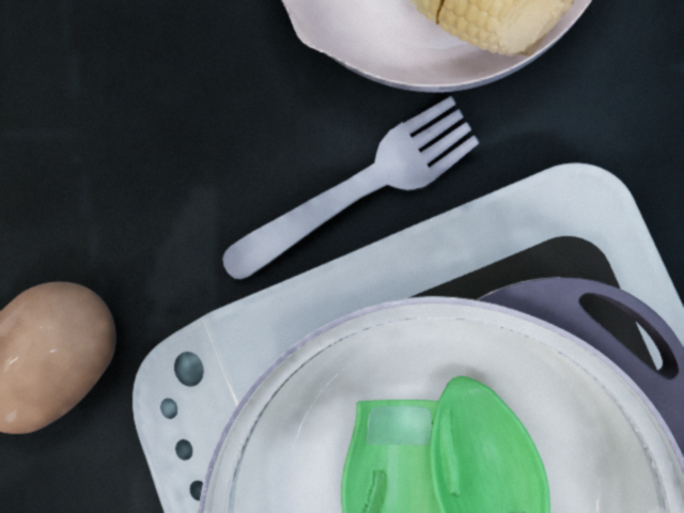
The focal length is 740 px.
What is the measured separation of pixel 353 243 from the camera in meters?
0.272

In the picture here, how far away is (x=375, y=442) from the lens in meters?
0.223

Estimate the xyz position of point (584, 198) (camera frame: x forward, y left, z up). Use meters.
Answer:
(0.229, -0.075, 0.018)

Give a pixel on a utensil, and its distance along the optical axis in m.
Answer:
(274, 239), 0.269 m

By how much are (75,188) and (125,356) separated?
0.223ft

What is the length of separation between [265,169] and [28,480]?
0.150m

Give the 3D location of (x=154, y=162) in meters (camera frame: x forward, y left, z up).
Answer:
(0.284, 0.072, 0.036)

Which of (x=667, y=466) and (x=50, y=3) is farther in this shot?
(x=50, y=3)

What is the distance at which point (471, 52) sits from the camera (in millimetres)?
266

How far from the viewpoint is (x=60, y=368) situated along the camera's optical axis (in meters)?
0.246

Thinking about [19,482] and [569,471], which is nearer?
[569,471]

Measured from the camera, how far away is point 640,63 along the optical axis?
0.261 m

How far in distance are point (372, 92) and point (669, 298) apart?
0.408ft

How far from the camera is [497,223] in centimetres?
23.3

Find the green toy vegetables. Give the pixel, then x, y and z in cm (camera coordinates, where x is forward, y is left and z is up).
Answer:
[463,462], at (22.0, -3.6, -6.1)

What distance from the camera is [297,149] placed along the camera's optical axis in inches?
10.89

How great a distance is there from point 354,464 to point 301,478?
0.022 metres

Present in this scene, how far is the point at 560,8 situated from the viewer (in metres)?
0.233

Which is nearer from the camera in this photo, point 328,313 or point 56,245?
point 328,313
